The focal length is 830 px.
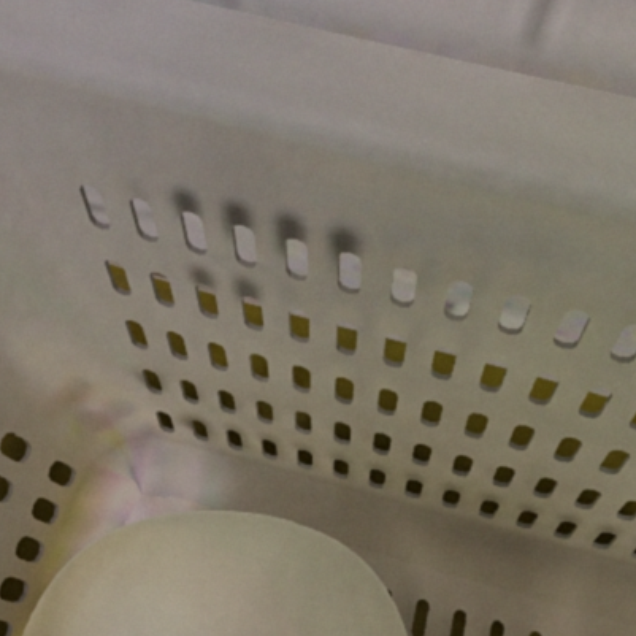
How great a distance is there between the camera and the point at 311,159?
9.6 cm

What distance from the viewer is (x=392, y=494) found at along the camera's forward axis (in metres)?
0.174

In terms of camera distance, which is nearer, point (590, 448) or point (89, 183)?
point (89, 183)

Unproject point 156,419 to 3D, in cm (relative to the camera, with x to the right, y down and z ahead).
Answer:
(-3.4, 2.1, 17.3)

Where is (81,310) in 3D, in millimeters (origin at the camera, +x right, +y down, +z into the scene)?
(-40, -1, 141)

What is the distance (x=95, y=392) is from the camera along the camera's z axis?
0.163m

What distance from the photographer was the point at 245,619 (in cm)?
11.3

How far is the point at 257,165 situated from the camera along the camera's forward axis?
0.327 feet

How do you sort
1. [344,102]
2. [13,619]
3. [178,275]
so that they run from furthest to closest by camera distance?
[13,619] > [178,275] > [344,102]

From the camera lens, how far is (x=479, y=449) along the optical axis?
0.146m

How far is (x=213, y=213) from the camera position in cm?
10.9

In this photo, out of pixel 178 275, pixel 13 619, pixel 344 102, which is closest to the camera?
pixel 344 102

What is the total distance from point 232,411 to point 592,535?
73 mm

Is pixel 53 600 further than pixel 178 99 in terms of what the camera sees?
Yes

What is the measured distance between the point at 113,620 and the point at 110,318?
50 millimetres

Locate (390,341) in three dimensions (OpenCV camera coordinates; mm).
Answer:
(17, 6, 201)

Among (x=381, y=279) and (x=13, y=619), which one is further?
(x=13, y=619)

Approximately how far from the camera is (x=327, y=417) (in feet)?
0.497

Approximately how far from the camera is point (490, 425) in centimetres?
13.7

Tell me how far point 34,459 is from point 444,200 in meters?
0.103

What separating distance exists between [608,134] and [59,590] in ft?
0.324

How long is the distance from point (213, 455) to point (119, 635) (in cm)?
6.9

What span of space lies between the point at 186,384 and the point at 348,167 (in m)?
0.111
